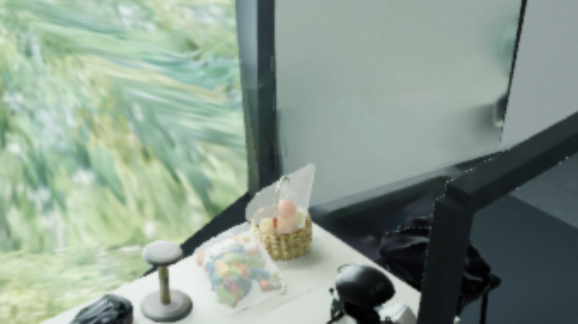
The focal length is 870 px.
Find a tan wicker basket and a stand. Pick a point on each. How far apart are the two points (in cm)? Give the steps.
Tan wicker basket: at (268, 241), depth ~ 296.6 cm
Stand: at (152, 307), depth ~ 277.5 cm
Offset in the image plane ~ 43.4 cm
Depth offset = 296.6 - 277.5 = 19.1 cm
Straight-line distance = sqrt(offset in the image plane**2 + depth offset**2) = sqrt(43.4**2 + 19.1**2) = 47.4 cm
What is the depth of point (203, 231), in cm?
432.6
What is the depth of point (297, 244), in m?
2.978
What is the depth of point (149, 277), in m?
2.940
